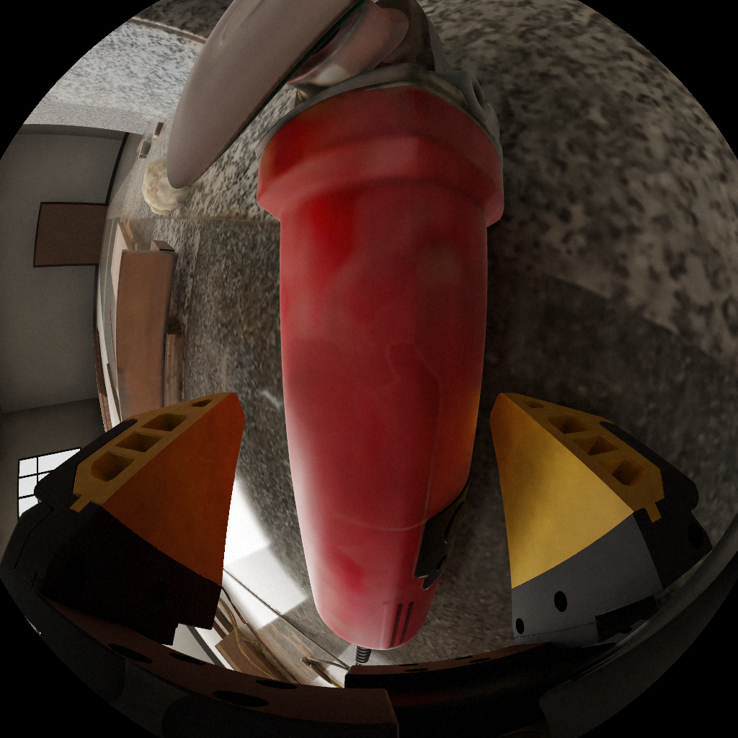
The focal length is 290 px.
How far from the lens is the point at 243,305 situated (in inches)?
8.57

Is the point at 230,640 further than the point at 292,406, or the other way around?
the point at 230,640

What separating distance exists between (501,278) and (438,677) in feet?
0.431

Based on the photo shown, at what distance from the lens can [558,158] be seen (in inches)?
3.18

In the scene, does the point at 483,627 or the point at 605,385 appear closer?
the point at 605,385

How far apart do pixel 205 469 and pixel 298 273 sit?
60 mm

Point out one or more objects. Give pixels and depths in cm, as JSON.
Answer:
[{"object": "red angle grinder", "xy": [376, 199], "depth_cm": 5.8}, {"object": "wide brown board", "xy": [172, 357], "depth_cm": 31.7}]

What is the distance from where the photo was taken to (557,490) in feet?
0.181

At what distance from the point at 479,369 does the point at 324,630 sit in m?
0.325

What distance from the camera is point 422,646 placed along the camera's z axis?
0.488ft

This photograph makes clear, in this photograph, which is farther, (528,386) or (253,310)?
(253,310)

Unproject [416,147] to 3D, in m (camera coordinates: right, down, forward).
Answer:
(0.010, -0.046, 0.048)

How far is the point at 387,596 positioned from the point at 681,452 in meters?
0.128

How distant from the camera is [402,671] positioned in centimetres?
4.2

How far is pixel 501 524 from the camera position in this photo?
0.375 ft

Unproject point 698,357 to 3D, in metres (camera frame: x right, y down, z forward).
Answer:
(0.124, -0.004, 0.059)

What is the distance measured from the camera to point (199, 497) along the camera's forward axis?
0.066 metres

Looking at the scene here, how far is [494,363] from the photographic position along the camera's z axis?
0.112 meters
